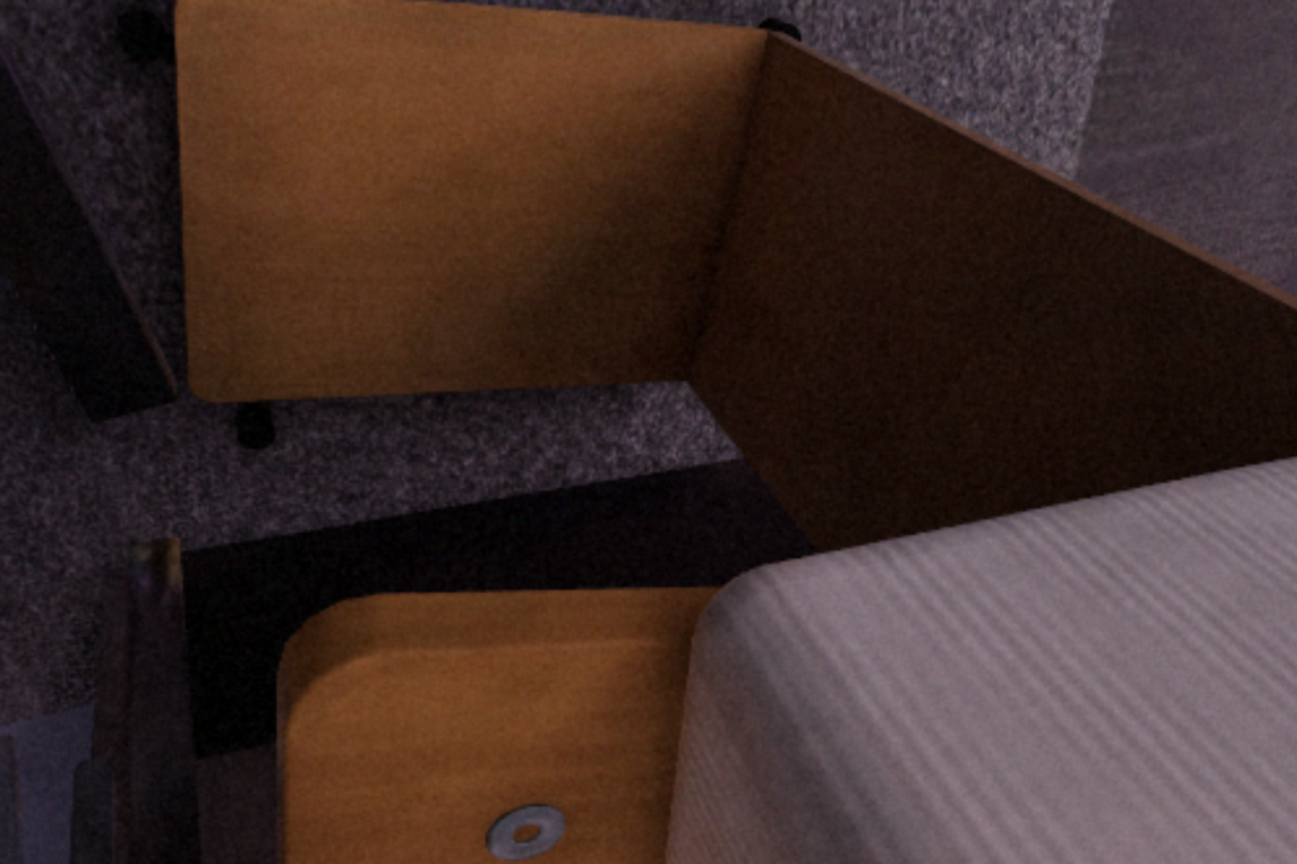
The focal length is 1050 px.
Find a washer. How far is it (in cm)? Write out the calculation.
Pixel: (499, 828)
Edges: (485, 845), (563, 819)
Size in the image = sqrt((563 - 485)^2 + (845 - 819)^2) = 82 px
Actual size ≈ 2.0 cm
Distance = focal length * actual size / size in the image = 1050 * 2.0 / 82 = 25.6 cm
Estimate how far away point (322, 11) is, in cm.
71.4
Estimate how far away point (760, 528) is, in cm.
100.9
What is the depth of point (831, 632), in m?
0.208
